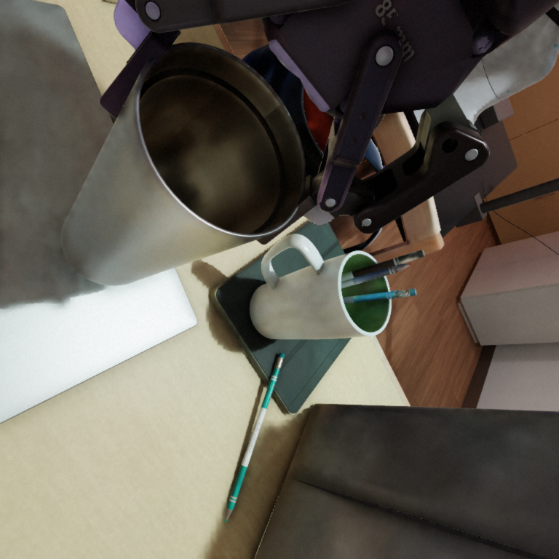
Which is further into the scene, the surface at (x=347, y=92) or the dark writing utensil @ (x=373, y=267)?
the dark writing utensil @ (x=373, y=267)
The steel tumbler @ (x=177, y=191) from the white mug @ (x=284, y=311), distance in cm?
~17.4 cm
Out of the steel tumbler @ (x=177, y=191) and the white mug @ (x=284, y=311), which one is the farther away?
the white mug
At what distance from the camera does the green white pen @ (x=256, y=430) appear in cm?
~39.0 cm
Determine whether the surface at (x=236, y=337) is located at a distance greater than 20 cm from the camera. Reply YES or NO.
YES
